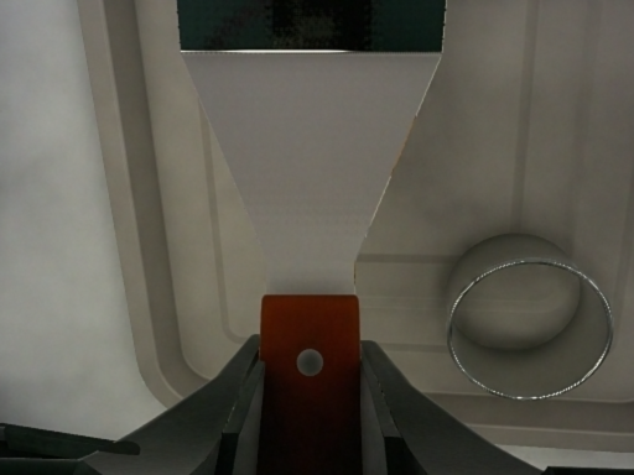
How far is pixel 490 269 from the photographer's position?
203 millimetres

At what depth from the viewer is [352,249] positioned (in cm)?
13.4

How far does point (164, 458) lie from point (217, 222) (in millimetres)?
182

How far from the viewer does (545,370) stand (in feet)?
0.75

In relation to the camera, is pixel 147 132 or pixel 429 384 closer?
pixel 147 132

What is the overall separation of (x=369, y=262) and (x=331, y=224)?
0.376 feet

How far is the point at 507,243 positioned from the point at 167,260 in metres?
0.15

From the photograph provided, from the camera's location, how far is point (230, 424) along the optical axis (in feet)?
0.29

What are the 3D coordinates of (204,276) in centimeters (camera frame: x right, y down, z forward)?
(-5.3, 1.8, 26.2)

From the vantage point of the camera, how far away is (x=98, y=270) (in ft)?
0.89

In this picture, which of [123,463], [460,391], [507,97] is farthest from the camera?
[460,391]

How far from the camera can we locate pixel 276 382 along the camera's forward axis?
121mm

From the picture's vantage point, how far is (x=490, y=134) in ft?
0.72

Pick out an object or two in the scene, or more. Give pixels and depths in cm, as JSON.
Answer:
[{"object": "silver round cutter ring", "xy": [573, 343], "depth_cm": 23.0}]

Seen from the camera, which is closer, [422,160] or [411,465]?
[411,465]

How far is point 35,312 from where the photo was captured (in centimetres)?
28.4

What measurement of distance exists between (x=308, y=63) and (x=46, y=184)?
0.17m

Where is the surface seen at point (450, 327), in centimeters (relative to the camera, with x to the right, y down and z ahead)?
(5.1, 3.4, 21.3)
